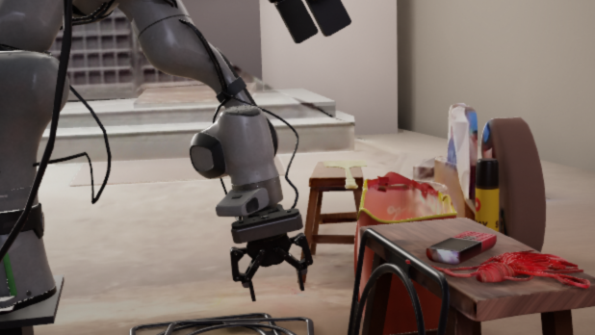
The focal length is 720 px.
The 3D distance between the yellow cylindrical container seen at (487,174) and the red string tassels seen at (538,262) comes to 1.15 m.
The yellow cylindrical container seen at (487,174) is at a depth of 2.03 m.
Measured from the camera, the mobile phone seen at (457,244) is 0.98 m away.
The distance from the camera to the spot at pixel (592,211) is 2.81 m.
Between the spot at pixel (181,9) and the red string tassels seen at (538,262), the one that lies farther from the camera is the spot at pixel (181,9).
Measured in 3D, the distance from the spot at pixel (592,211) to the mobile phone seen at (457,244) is 2.06 m.
